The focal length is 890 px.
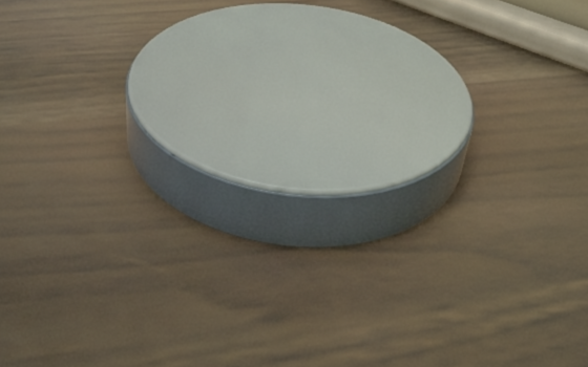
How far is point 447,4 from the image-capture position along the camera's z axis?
0.284 m

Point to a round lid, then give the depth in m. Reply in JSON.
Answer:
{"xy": [390, 145], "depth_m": 0.204}

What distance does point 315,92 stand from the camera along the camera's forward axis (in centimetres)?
21.9

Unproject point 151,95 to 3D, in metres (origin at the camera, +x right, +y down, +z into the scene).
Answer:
(-0.034, -0.021, 0.211)

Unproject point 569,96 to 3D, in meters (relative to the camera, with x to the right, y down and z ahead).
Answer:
(0.080, -0.025, 0.260)

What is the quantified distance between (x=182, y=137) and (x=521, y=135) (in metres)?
0.096

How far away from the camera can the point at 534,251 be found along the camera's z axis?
0.205 meters

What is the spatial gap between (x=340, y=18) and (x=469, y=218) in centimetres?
7.3

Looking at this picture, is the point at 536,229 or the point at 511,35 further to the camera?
the point at 511,35

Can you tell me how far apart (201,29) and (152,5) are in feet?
0.163

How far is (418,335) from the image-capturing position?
18.2 centimetres

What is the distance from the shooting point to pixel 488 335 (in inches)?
7.24

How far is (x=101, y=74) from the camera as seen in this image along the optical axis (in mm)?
247

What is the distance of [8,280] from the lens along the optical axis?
0.601ft

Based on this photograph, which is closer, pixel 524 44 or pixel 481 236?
pixel 481 236

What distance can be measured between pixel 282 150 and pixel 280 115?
0.014m

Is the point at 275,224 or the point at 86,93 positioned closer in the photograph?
the point at 275,224

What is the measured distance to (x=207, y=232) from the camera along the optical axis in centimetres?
20.0
